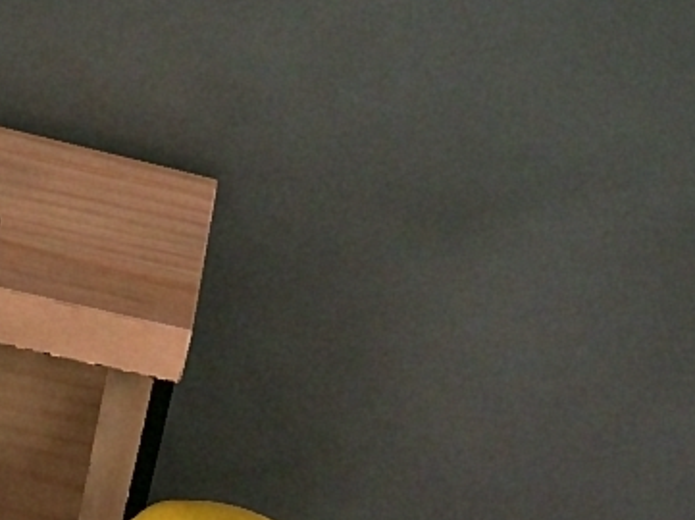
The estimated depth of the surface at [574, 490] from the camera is 42.9 centimetres.
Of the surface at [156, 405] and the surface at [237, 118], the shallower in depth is the surface at [156, 405].
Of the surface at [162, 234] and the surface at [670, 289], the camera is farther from the surface at [670, 289].
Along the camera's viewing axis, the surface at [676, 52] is 36.5 centimetres out.
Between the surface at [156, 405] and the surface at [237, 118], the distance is 12.1 centimetres.
